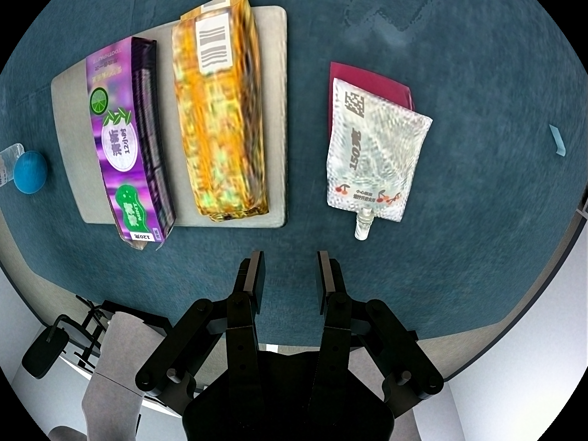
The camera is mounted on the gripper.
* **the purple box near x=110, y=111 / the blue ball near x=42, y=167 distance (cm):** 22.5
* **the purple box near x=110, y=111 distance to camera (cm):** 12.4
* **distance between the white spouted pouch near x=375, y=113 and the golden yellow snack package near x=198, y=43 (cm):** 13.7
